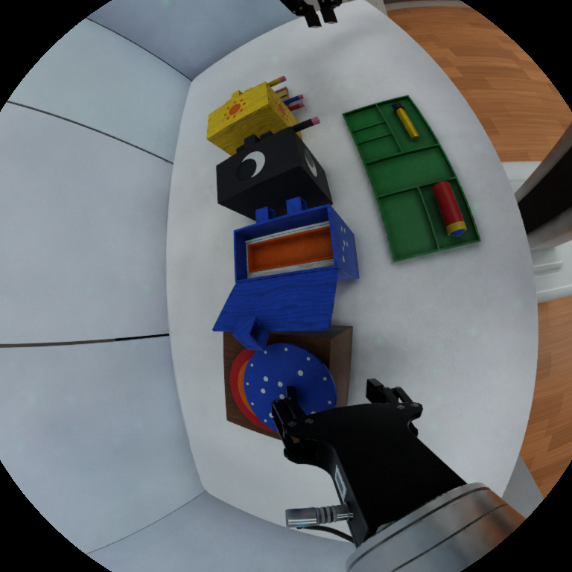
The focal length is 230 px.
how far is it the red cylinder located at (x=448, y=211) to the blue box located at (x=302, y=296)
Write numbers in words.
One hundred eighty-one millimetres.
Tell me the depth offset from the red cylinder located at (x=448, y=211) to point (x=388, y=333). Write numbers in words.
Fifty millimetres.
Quick one: depth of the blue box located at (x=302, y=296)? Write numbers in words.
One hundred sixty-nine millimetres.
I want the depth gap: how far behind the yellow cylinder located at (x=409, y=125) is point (x=519, y=193)? Write numbers in words.
One hundred forty-three millimetres.
Point (x=482, y=202) vs point (x=347, y=477): how much deeper into the scene is the first? Write numbers in words.
One hundred twenty millimetres.
What distance separates point (x=449, y=187) from the camera? Write numbers in words.
One hundred eighty-nine millimetres.
